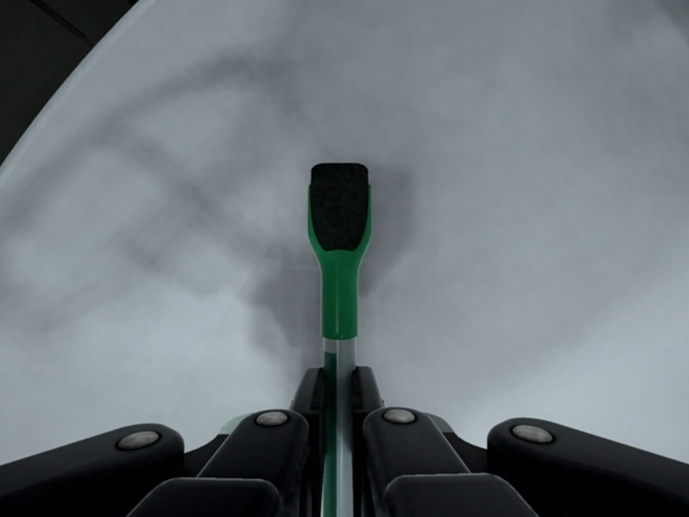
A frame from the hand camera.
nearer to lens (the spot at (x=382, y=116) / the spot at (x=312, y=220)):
the spot at (x=312, y=220)
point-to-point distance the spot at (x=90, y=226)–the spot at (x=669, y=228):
243 mm
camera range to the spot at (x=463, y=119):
138 mm
